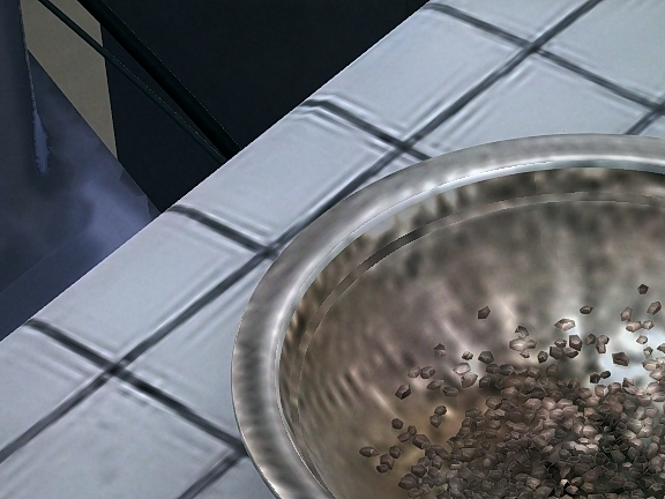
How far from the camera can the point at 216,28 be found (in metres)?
0.98

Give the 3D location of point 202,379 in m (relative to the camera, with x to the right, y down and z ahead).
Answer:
(-0.027, 0.027, 0.630)

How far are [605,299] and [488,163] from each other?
0.122 ft

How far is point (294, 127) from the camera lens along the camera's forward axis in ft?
2.27

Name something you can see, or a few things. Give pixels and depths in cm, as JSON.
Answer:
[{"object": "round metallic bowl", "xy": [419, 243], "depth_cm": 60.9}]

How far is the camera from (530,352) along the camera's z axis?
0.61 meters

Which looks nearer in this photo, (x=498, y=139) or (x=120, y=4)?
(x=498, y=139)

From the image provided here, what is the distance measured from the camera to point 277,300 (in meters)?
0.58

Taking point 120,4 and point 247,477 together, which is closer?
point 247,477

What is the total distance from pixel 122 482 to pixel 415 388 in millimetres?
63

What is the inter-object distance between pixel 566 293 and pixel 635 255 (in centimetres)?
1.6

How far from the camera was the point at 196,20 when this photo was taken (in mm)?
984

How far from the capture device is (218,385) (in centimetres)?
62.8

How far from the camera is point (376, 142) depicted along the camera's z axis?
0.69m

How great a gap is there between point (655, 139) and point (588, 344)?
0.04 metres

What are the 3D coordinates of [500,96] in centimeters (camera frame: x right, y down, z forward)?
(3.9, -3.6, 69.8)

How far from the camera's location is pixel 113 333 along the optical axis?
0.64m

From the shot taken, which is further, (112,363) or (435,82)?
(435,82)
